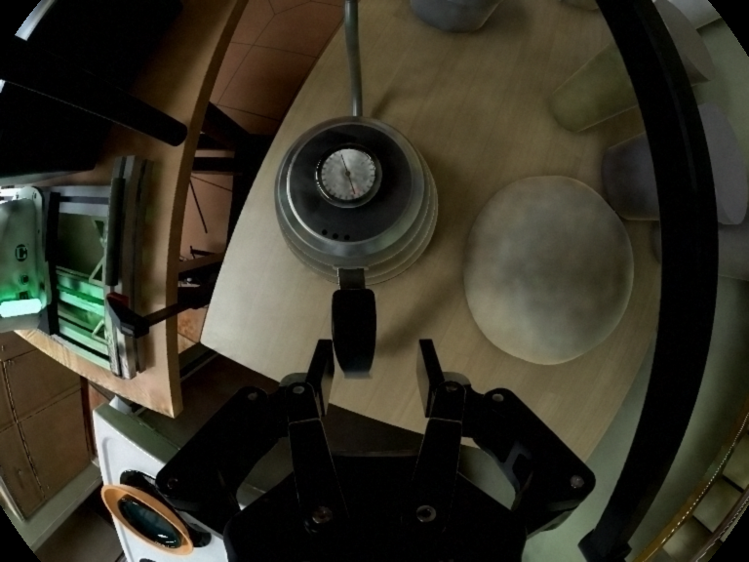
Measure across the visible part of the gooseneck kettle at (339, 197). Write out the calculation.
Physical span ≈ 9.4 cm
Opposite edges: (279, 223), (425, 161)
Span in pixels = √((425 - 279)² + (223 - 161)²) = 159 px
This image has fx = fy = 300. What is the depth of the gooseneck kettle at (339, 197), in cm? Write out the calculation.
Depth = focal length × physical span / span in pixels = 300 × 9.4 / 159 = 17.7 cm
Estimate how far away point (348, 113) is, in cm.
25.2
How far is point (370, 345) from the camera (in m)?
0.166
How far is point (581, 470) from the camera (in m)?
0.065
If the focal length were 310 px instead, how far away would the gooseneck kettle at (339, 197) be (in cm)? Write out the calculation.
Depth = focal length × physical span / span in pixels = 310 × 9.4 / 159 = 18.3 cm
